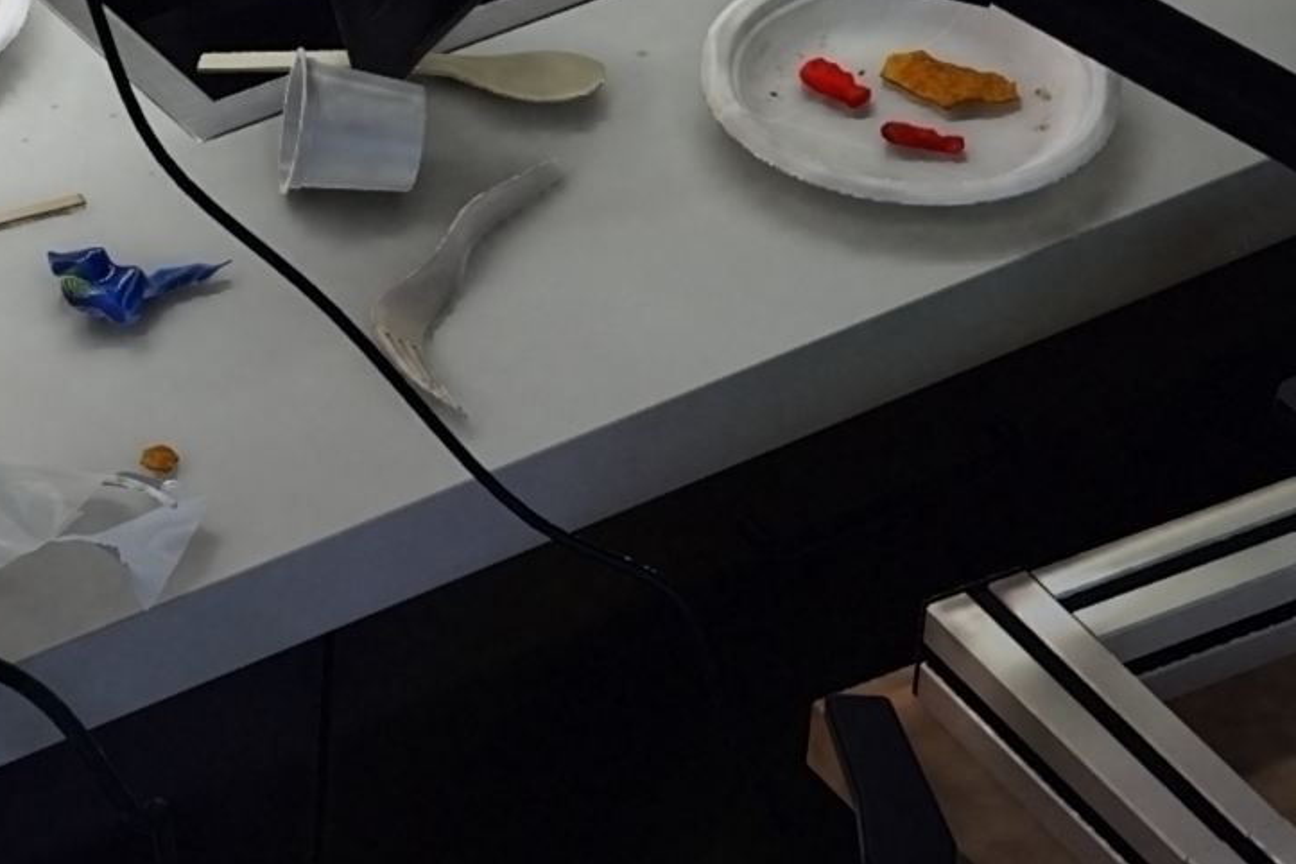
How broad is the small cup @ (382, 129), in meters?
Maybe 0.04 meters.

